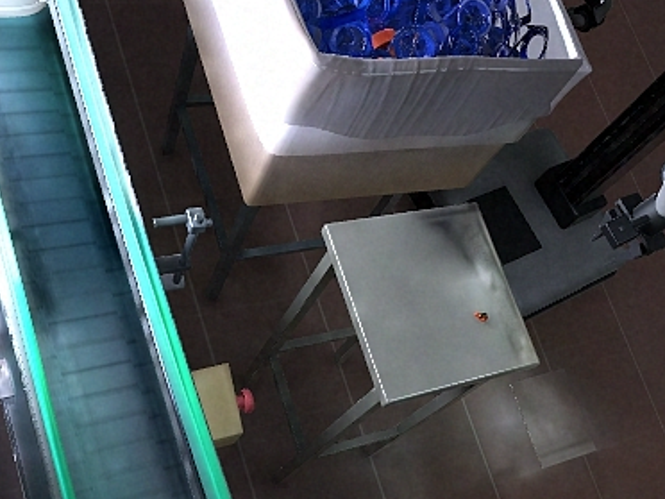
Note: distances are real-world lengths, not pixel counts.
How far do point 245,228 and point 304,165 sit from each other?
360 mm

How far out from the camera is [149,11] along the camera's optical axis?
7.813ft

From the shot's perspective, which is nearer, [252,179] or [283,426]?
[252,179]

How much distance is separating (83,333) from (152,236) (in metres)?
1.022

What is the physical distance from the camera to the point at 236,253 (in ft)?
6.040

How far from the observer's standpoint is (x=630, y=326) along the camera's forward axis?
95.48 inches

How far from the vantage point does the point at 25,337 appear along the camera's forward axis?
0.958 meters

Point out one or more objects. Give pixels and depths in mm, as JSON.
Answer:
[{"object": "metal stool", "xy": [444, 267], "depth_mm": 1389}]

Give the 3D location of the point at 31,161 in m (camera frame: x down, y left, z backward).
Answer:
(-0.112, 0.395, -1.165)

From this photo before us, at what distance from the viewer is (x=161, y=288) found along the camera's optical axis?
1.051 meters

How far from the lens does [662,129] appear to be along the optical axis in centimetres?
189.2

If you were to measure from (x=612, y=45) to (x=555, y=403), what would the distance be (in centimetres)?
140.7

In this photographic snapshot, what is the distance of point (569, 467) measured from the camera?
7.047 feet

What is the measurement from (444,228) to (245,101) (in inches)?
15.14

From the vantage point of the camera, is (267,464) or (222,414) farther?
(267,464)

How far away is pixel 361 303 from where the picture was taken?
131.1 centimetres

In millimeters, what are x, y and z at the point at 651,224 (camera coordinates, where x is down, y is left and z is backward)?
(-40, -503, -1278)

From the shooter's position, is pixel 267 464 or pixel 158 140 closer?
pixel 267 464
